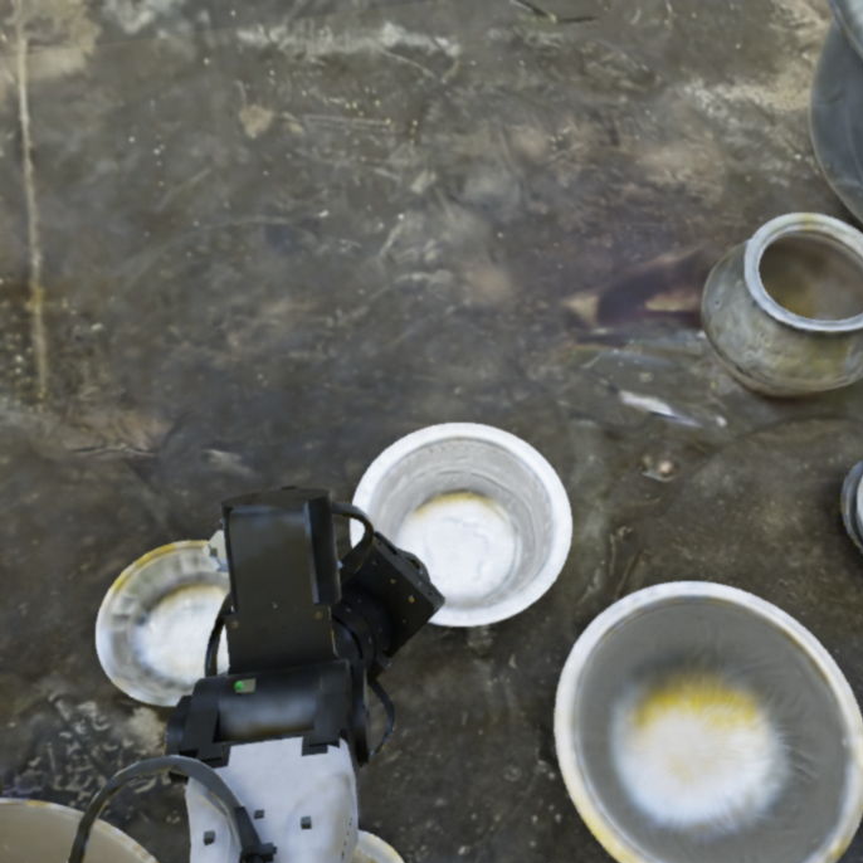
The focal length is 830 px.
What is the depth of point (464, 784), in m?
0.628
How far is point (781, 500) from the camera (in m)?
0.756
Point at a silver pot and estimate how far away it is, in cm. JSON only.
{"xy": [786, 312], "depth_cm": 70.6}
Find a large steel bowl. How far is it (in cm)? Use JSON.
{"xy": [668, 712], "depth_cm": 66.0}
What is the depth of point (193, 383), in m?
0.770
